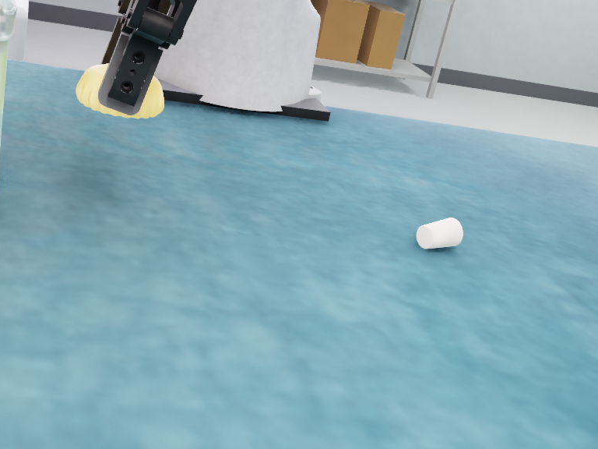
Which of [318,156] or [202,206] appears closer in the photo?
[202,206]

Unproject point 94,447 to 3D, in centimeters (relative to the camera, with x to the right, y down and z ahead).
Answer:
(-7.4, 8.0, 31.3)

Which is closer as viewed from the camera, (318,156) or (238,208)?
(238,208)

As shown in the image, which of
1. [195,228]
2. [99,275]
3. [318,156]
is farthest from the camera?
[318,156]

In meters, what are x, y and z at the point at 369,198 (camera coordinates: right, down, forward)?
(0.051, -0.019, 0.632)

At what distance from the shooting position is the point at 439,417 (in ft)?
1.251

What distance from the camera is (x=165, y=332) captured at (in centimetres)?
39.7

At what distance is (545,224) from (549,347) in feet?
0.700

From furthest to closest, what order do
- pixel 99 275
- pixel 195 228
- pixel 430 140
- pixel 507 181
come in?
1. pixel 430 140
2. pixel 507 181
3. pixel 195 228
4. pixel 99 275

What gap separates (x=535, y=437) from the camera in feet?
1.257

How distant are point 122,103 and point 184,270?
0.093 meters

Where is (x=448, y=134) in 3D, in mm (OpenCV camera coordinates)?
(148, -89, 863)

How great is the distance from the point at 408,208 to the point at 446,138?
237mm

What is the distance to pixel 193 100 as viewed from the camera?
0.758 meters

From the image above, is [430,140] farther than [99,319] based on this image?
Yes

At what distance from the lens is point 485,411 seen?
1.294 feet

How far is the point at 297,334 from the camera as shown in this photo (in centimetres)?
42.3

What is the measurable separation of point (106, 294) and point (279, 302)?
8.9 centimetres

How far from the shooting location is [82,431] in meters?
0.319

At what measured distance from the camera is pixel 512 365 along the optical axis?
440 mm

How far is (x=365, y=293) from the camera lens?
48.2 centimetres

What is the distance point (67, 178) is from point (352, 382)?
248mm

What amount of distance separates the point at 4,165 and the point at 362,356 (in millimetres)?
268
